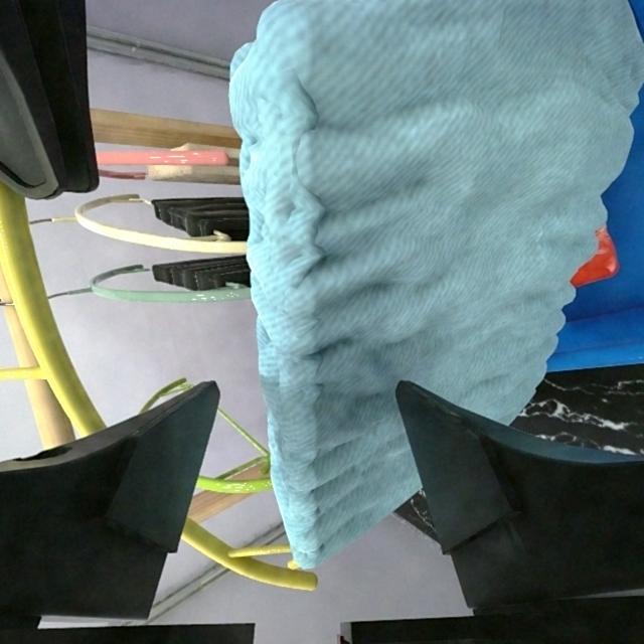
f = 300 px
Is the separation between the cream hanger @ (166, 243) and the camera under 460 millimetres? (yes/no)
yes
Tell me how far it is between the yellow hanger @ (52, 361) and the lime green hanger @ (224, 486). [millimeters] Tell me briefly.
Looks like 206 millimetres.
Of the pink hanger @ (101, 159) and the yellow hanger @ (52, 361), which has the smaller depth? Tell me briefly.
The yellow hanger.
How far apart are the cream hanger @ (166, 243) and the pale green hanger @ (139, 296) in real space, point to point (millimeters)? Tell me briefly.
Around 66 millimetres.
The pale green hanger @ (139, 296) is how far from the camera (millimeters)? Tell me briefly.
317 millimetres or so.
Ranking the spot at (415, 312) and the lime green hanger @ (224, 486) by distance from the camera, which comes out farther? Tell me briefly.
the lime green hanger @ (224, 486)
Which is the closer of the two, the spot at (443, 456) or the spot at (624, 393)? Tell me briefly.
It looks like the spot at (443, 456) is nearer.
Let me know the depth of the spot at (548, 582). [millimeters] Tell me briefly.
61 millimetres.
